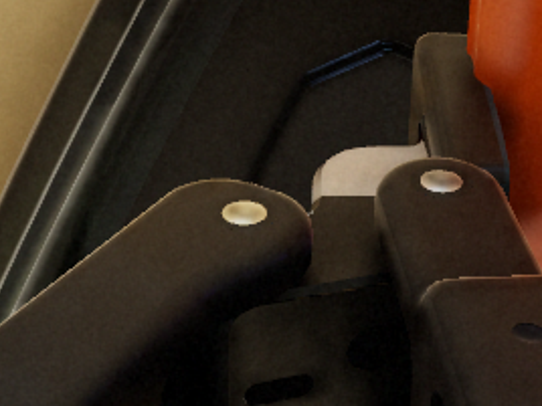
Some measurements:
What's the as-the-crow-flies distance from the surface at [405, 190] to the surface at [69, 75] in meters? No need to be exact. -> Around 0.10 m.
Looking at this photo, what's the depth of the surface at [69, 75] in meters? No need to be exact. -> Around 0.21 m.
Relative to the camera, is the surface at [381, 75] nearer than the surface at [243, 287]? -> No.
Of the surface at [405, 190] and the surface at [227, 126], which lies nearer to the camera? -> The surface at [405, 190].
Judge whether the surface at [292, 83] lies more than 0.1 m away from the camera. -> Yes.
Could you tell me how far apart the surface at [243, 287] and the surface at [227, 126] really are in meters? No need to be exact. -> Around 0.15 m.
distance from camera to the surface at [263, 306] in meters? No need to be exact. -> Around 0.12 m.
